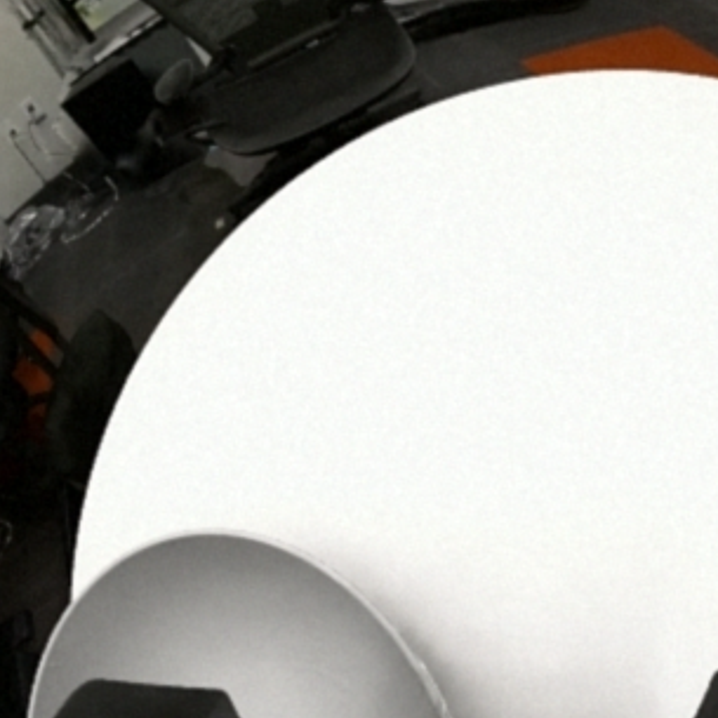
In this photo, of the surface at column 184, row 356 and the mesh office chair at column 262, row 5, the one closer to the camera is the surface at column 184, row 356.
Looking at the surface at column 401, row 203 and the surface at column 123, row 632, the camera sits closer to the surface at column 123, row 632.
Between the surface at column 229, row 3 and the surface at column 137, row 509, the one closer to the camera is the surface at column 137, row 509.
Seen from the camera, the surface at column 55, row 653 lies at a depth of 17 cm.
